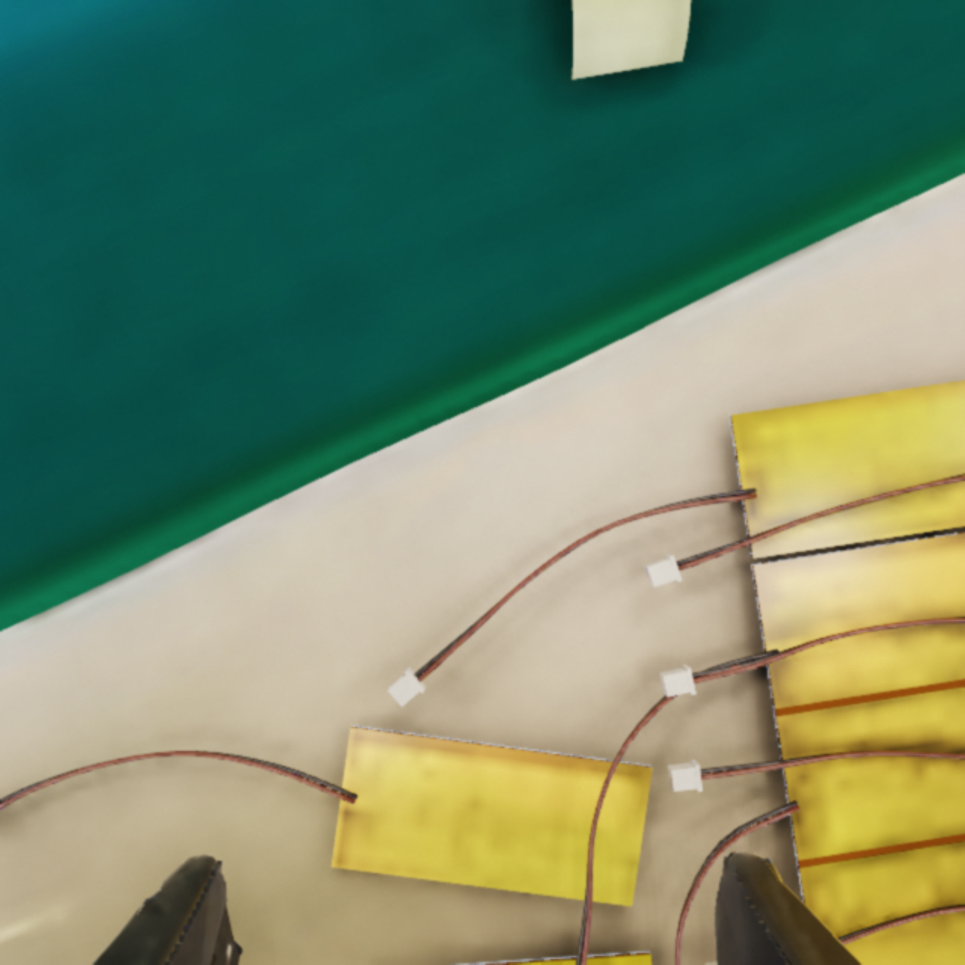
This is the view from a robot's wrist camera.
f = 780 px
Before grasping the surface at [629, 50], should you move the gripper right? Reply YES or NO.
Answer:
YES
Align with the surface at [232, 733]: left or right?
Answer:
left
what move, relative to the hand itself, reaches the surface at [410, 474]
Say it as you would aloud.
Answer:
left nine millimetres, up thirty-five millimetres and forward forty-seven millimetres
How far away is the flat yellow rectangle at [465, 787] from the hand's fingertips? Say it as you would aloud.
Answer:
twenty-six millimetres
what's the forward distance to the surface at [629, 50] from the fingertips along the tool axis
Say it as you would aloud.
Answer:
seventy-nine millimetres
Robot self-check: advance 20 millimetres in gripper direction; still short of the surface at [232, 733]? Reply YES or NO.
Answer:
YES
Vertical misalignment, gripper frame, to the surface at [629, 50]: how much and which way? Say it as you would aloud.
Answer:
up ninety-five millimetres
